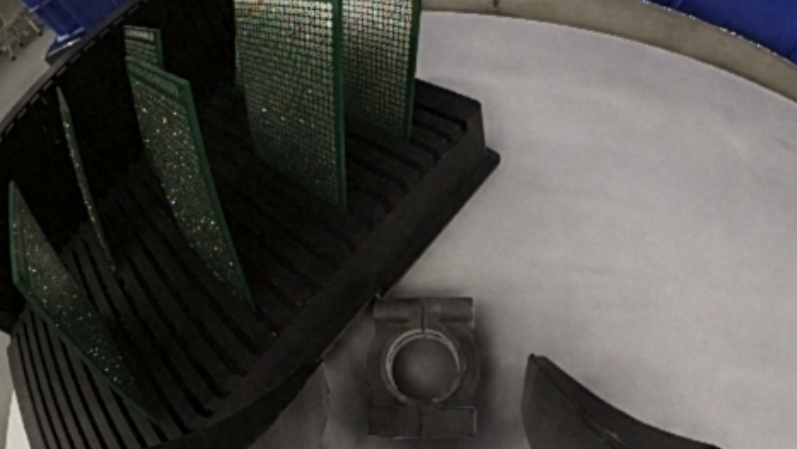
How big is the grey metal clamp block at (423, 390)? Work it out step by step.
True size ≈ 4.7 cm
Edges: (423, 306), (423, 438)
Apparent size = 438 - 306 = 132 px
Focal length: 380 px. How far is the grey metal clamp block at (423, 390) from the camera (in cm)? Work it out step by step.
Distance = focal length · true size / apparent size = 380 · 4.7 / 132 = 13.5 cm
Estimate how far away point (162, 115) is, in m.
0.083
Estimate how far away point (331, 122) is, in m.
0.109
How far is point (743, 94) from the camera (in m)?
0.202
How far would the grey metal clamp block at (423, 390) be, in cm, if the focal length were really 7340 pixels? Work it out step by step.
Distance = focal length · true size / apparent size = 7340 · 4.7 / 132 = 261.3 cm
